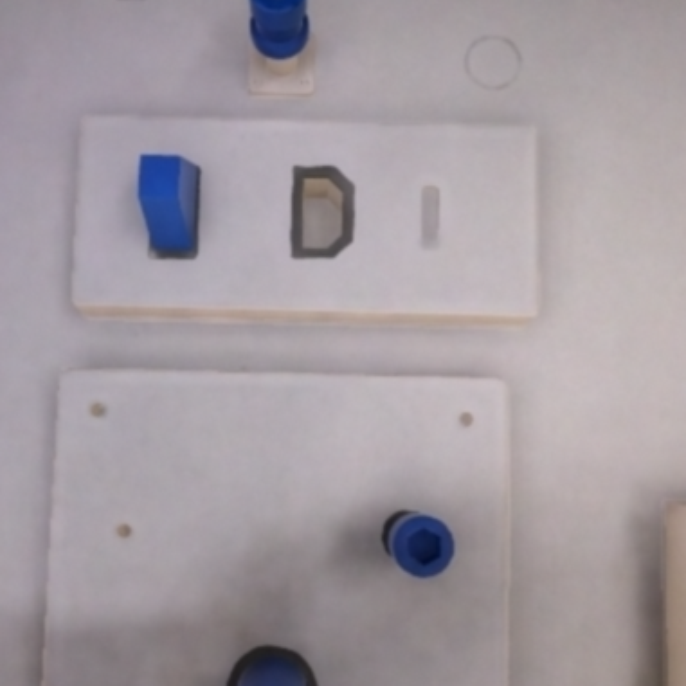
Query: Give the depth of the point at (184, 249) relative to the camera. In mm, please. Number only.
Result: 145
Query: Depth of the point at (189, 397) from the viewer? In mm, please. Number only.
Result: 138
Query: What's the range from the camera to the point at (283, 488)? In mm, please. Number only.
Result: 134
